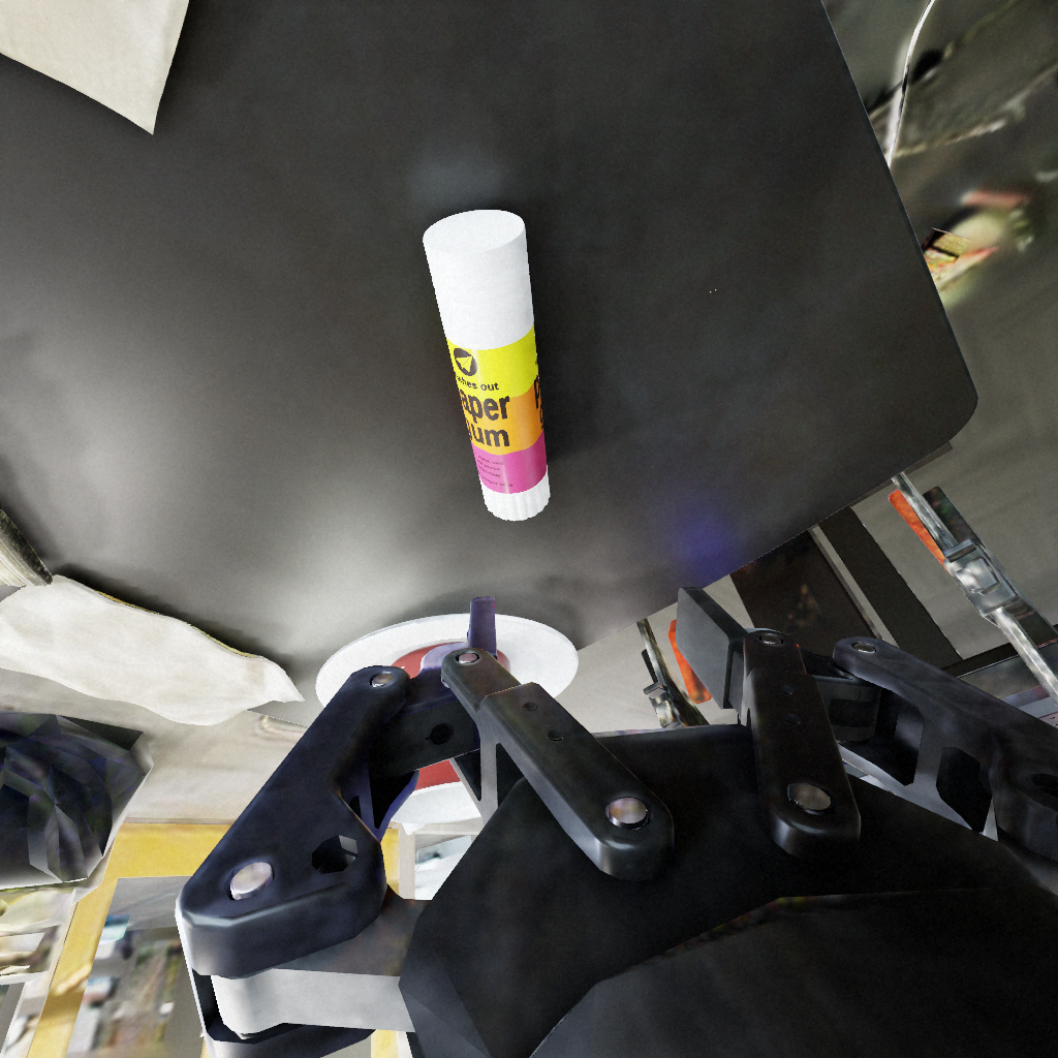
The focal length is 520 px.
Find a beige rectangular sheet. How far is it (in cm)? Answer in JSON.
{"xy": [162, 649], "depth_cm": 31.0}
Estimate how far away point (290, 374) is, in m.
0.195
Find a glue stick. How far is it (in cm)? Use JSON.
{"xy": [509, 409], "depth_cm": 18.5}
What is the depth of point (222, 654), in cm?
32.1
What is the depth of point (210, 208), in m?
0.151
